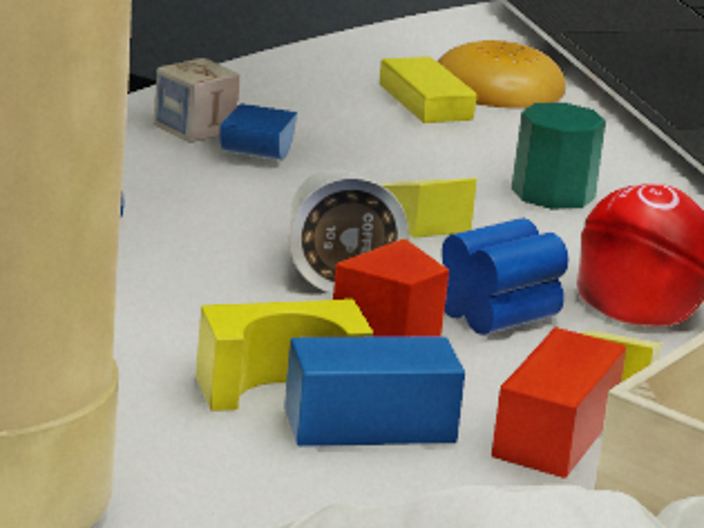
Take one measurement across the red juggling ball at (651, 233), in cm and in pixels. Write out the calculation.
True size ≈ 5.9 cm
Endpoints: (642, 324), (657, 183)
Apparent size = √((657 − 642)² + (324 − 183)²) = 142 px
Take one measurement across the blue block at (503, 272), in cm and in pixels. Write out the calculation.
True size ≈ 4.4 cm
Endpoints: (492, 223), (517, 326)
Apparent size = √((517 − 492)² + (326 − 223)²) = 106 px
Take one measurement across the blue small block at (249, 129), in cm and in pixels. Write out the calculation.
True size ≈ 3.7 cm
Endpoints: (220, 125), (292, 136)
Apparent size = √((292 − 220)² + (136 − 125)²) = 73 px
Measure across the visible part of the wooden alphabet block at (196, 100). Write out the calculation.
True size ≈ 4.1 cm
Endpoints: (154, 100), (238, 100)
Apparent size = 238 − 154 = 84 px
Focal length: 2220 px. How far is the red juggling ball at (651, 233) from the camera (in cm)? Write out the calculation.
Depth = focal length × true size / apparent size = 2220 × 5.9 / 142 = 92.2 cm
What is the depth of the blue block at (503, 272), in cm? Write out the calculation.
Depth = focal length × true size / apparent size = 2220 × 4.4 / 106 = 92.2 cm
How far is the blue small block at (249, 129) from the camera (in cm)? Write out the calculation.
Depth = focal length × true size / apparent size = 2220 × 3.7 / 73 = 112.5 cm
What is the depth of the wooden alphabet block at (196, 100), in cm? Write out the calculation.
Depth = focal length × true size / apparent size = 2220 × 4.1 / 84 = 108.4 cm
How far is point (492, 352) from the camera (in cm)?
89.2
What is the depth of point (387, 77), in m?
1.173
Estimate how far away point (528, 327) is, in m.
0.916
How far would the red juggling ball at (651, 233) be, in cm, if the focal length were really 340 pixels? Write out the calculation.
Depth = focal length × true size / apparent size = 340 × 5.9 / 142 = 14.1 cm
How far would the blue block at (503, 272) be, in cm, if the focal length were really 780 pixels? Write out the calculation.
Depth = focal length × true size / apparent size = 780 × 4.4 / 106 = 32.4 cm
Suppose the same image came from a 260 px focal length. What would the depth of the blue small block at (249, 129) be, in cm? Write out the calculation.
Depth = focal length × true size / apparent size = 260 × 3.7 / 73 = 13.2 cm
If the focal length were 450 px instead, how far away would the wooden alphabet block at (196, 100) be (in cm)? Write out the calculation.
Depth = focal length × true size / apparent size = 450 × 4.1 / 84 = 22.0 cm
